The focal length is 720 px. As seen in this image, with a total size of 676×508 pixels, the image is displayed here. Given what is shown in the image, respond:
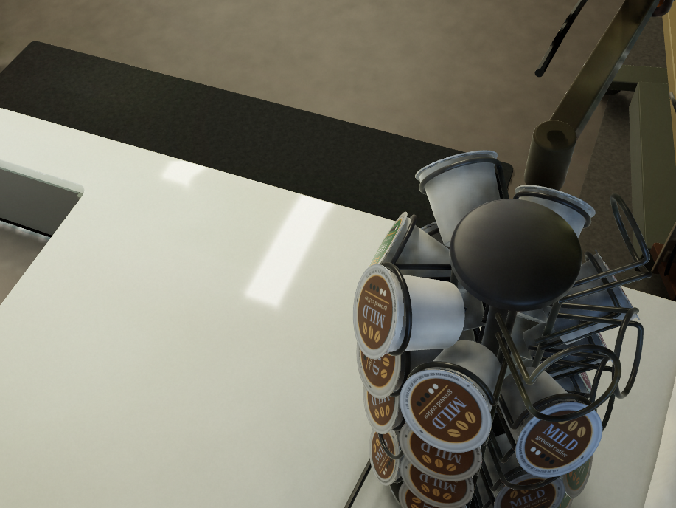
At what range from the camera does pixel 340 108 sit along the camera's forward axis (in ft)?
7.00

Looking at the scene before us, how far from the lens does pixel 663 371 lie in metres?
0.69

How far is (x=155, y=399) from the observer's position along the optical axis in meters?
0.71

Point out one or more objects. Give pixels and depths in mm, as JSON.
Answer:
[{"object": "black pod rack", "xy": [498, 241], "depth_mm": 375}]

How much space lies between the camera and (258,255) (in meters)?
0.80

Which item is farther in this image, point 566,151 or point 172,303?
point 172,303

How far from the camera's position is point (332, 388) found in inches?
27.82

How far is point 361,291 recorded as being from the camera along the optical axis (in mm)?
399

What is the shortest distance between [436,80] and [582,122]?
1775mm

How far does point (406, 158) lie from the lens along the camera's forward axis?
199.7cm

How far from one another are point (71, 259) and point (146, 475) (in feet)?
0.91

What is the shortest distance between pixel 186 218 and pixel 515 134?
1.40 metres

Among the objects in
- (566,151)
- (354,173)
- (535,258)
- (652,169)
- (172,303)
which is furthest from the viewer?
(354,173)

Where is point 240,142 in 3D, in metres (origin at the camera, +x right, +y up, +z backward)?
(-0.280, 0.319, -2.075)

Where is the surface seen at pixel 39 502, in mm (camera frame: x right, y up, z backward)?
(-275, -229, -664)

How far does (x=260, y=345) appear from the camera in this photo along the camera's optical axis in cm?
73.8

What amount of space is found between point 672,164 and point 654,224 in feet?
0.58

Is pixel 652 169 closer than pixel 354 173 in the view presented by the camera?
Yes
